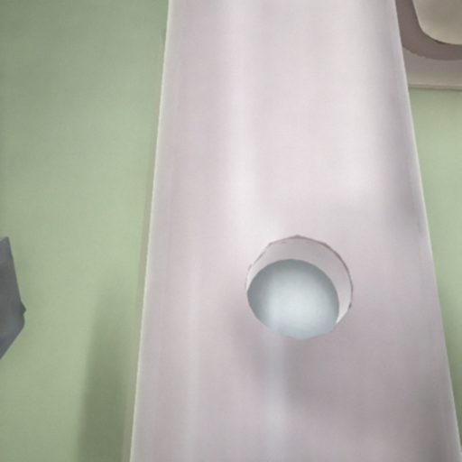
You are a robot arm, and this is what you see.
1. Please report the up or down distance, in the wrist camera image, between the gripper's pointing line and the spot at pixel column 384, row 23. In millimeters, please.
up: 35 mm
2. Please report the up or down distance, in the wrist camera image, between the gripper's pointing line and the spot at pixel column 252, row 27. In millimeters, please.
up: 34 mm
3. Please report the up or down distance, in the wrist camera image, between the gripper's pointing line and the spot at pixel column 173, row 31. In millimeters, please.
up: 34 mm
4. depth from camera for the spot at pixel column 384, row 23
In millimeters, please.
73 mm
